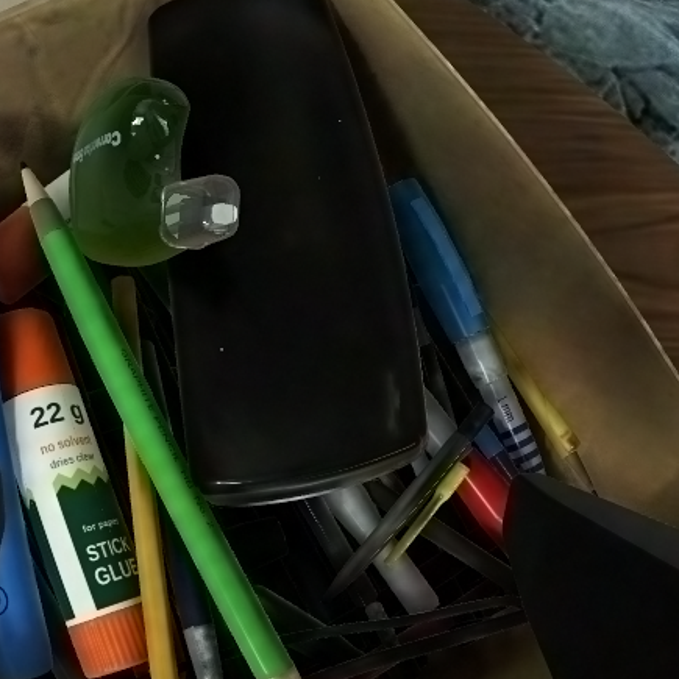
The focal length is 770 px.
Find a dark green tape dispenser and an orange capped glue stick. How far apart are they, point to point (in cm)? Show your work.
Dark green tape dispenser: at (125, 119), depth ≈ 18.7 cm
Orange capped glue stick: at (53, 476), depth ≈ 18.3 cm
Gap in the image plane ≈ 9.0 cm
Depth gap = 18.7 - 18.3 = 0.4 cm
Distance = √(gap in the image plane² + depth gap²) = √(9.0² + 0.4²) = 9.0 cm
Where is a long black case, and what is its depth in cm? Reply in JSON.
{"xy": [317, 342], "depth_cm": 18.3}
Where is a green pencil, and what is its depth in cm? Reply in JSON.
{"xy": [258, 643], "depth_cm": 16.4}
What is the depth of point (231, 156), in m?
0.20
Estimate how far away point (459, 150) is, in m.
0.21
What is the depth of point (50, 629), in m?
0.19
